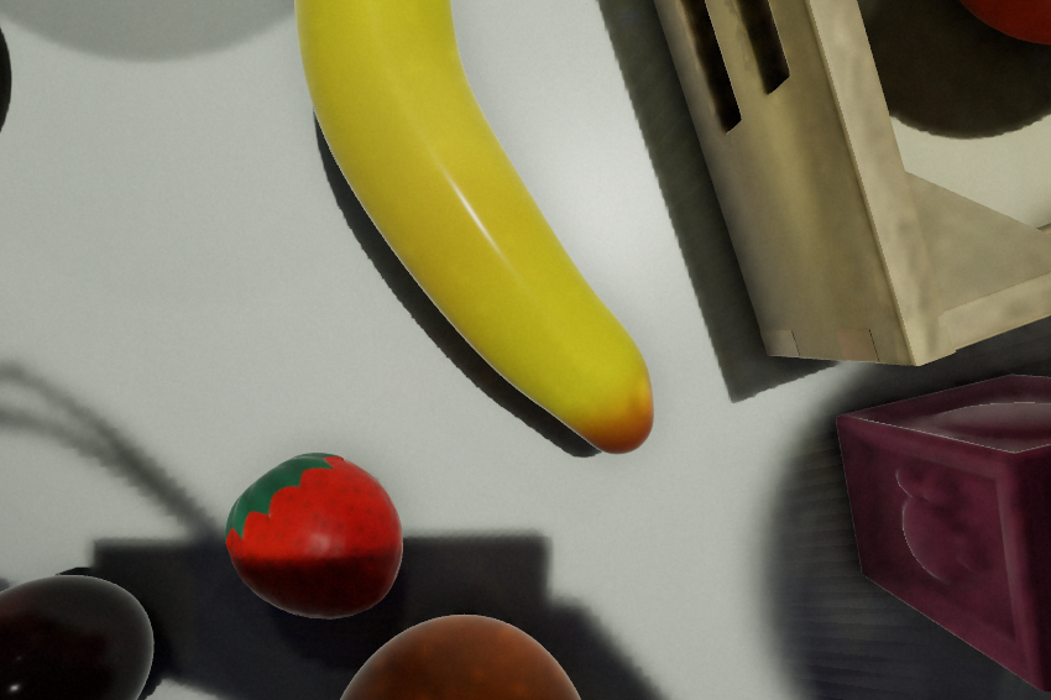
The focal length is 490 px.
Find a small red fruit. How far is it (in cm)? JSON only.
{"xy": [296, 515], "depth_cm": 11.7}
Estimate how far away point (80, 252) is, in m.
0.150
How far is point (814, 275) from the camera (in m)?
0.114
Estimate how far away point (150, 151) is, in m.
0.146
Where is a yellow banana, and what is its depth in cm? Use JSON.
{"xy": [450, 172], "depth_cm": 10.5}
